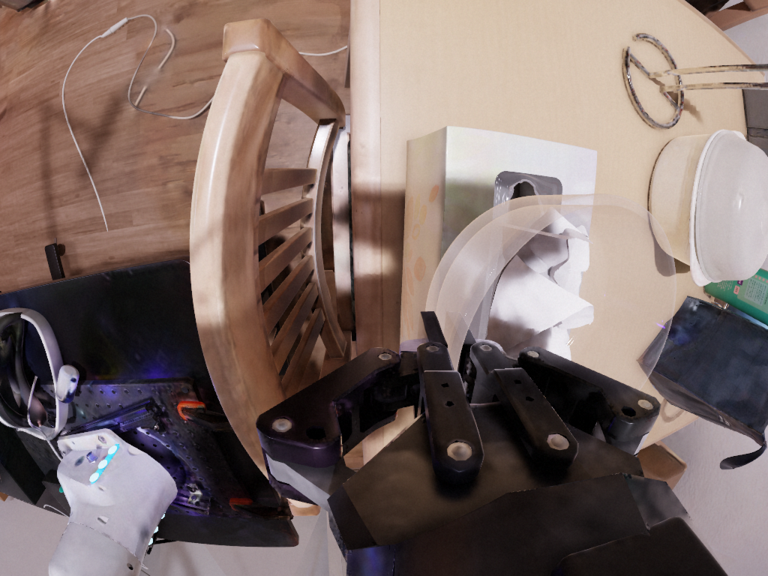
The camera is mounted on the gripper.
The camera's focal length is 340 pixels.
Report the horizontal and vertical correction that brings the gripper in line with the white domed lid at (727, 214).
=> Right by 35.2cm / up by 7.6cm.
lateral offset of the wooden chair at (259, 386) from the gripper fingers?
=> Left by 13.5cm.
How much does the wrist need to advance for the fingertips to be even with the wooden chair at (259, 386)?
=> 8.1cm.
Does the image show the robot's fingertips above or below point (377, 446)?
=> Above.
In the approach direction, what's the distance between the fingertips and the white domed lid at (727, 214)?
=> 8.6cm.
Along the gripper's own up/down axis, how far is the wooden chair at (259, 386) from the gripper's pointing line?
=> Down by 9.5cm.
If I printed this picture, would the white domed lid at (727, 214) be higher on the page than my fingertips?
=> Yes.
